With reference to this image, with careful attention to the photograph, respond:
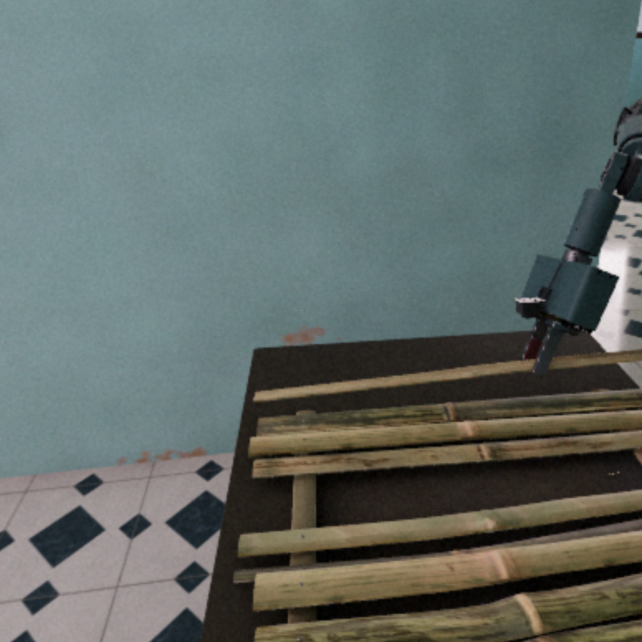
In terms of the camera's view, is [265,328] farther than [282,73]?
Yes

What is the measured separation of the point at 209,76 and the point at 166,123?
13.2 centimetres

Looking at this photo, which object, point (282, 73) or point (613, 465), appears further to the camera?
point (282, 73)

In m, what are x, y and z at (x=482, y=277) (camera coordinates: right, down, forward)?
(0.406, -0.113, 1.326)

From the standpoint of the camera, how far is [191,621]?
1144 mm

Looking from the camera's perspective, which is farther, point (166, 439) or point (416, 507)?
point (166, 439)

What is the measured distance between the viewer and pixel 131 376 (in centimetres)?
139.9

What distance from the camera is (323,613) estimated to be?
586 mm

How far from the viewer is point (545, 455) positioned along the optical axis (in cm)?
71.7

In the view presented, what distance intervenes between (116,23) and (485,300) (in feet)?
3.358

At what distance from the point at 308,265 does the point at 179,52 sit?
52.9 cm

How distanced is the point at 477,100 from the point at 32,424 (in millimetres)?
1330

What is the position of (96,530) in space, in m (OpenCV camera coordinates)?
(-0.512, 0.474, 1.353)

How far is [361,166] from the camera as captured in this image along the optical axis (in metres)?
1.172

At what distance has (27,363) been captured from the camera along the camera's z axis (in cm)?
136.2

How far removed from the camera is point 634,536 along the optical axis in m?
0.587

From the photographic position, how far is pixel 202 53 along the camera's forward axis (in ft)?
3.425
